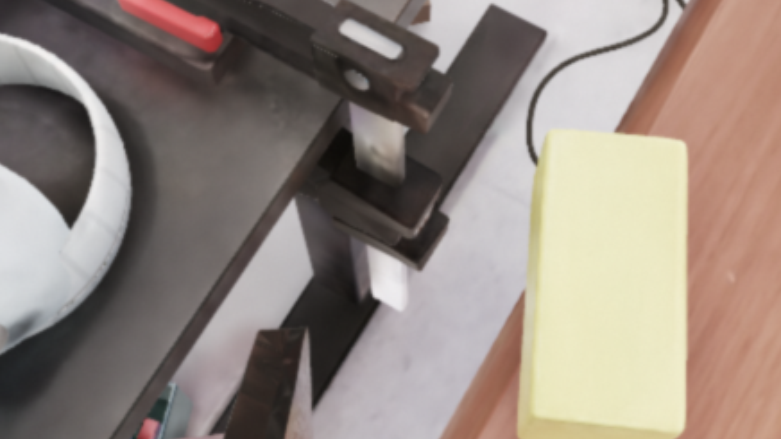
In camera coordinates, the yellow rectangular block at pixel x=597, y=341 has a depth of 203 millimetres.
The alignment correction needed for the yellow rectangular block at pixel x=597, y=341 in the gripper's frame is 8 millimetres to the right and 15 millimetres down.
